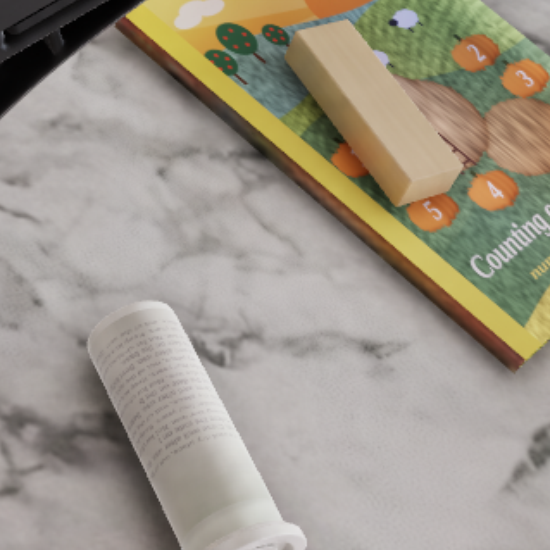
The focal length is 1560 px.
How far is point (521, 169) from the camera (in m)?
0.566
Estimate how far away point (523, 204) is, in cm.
55.6
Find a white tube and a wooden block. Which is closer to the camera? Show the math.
White tube: at (190, 457), depth ≈ 43.2 cm
Wooden block: at (399, 157), depth ≈ 53.2 cm
Compare the depths: 43.2 < 53.2
Answer: white tube
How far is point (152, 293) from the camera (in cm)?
50.2
